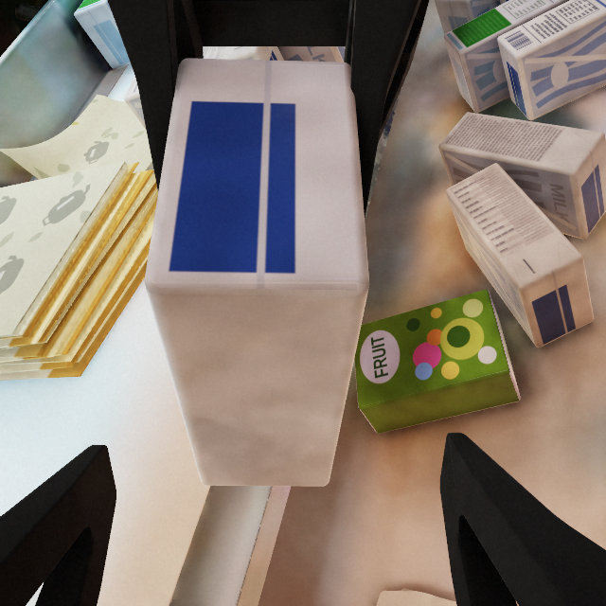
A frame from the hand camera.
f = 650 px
### Which of the white carton at pixel (x=235, y=225) and the green carton at pixel (x=472, y=363) is at the front, depth-wise? Reply in plain English.
That's the white carton.

### Looking at this photo, would you say the spot at (x=200, y=398) is nearer to the camera than the spot at (x=84, y=467)? Return a boolean.
false

### 10 cm: is the spot at (x=293, y=408) farther than that from the camera? Return a boolean.
true

### How much distance separates the camera from the spot at (x=118, y=116)? Roughly is fine. Reply in plain English.
Approximately 58 cm.

### am i right that the spot at (x=89, y=20) is further from camera than the spot at (x=397, y=362)
Return a boolean.
true

### What's the spatial distance between the green carton at pixel (x=472, y=363) and the white carton at pixel (x=235, y=225)? Roughly is fine. Reply in plain English.
They're about 29 cm apart.

### How much distance lies between the spot at (x=89, y=20) and the spot at (x=200, y=398), point to point? Roughly is fine. Reply in plain English.
About 59 cm apart.

### How long would a straight line from the spot at (x=118, y=116) to the spot at (x=397, y=362) be? Roughly is fine. Reply in plain English.
~34 cm

